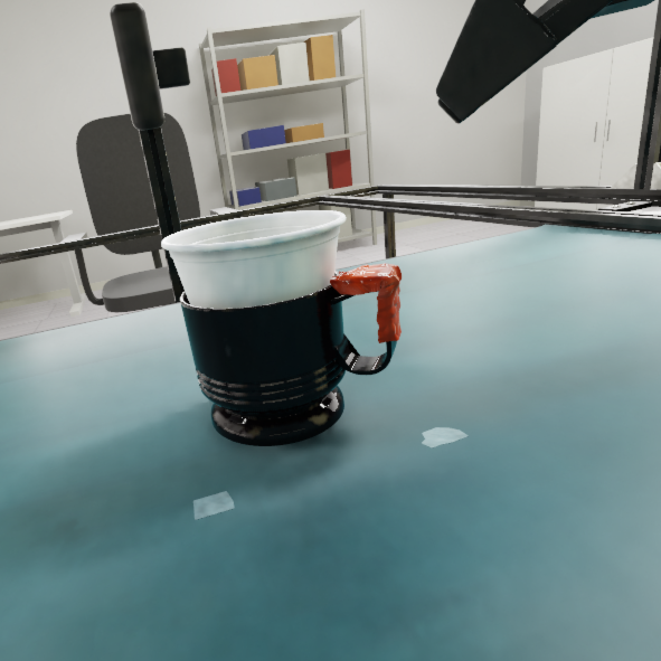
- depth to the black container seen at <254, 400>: 19.4 cm.
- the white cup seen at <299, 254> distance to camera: 17.9 cm.
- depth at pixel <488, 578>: 14.1 cm.
